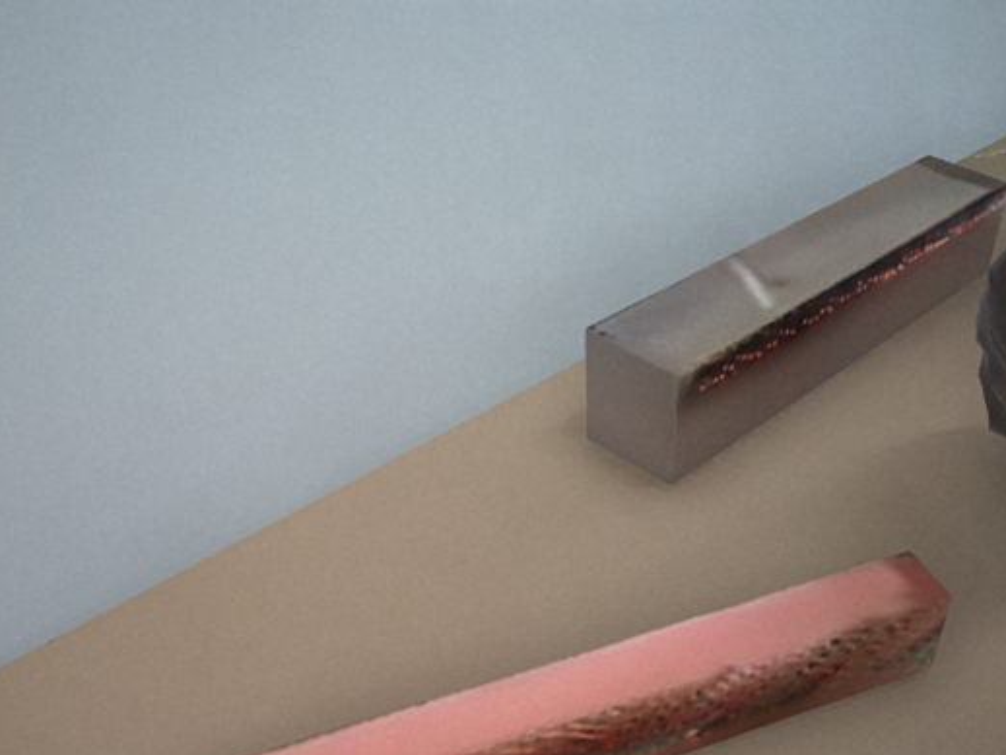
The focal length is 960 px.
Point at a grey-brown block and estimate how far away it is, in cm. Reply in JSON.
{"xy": [711, 389], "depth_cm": 20.1}
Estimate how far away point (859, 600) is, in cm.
15.4
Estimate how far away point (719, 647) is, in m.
0.15
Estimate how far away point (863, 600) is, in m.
0.15
